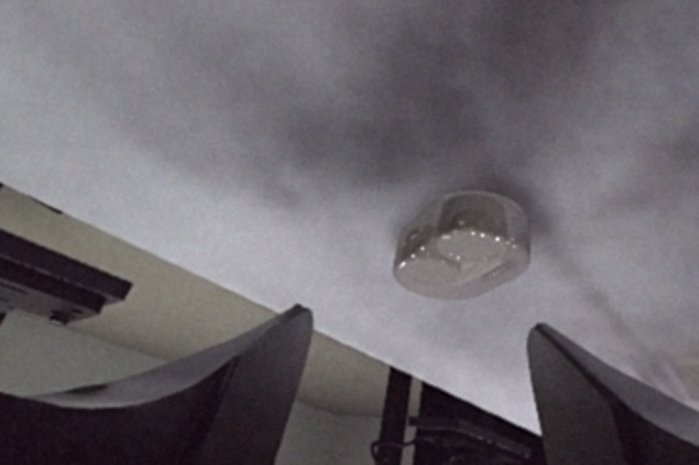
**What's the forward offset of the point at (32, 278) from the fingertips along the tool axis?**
0.058m along the approach axis.

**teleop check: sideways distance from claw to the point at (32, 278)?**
0.219m to the left to line up with the point at (32, 278).

